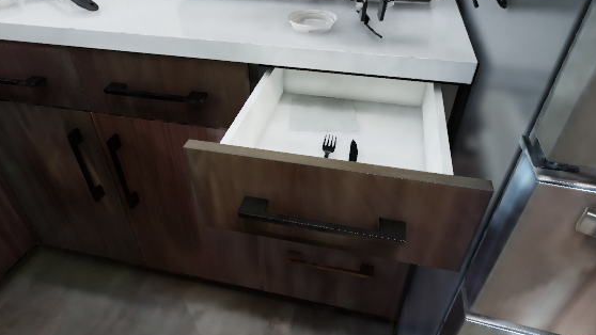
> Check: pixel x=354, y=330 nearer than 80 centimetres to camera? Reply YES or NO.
NO
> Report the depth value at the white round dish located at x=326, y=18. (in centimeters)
76.3
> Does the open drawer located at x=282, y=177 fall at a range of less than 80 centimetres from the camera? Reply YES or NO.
YES
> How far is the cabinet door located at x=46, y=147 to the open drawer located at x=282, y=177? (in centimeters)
79.5
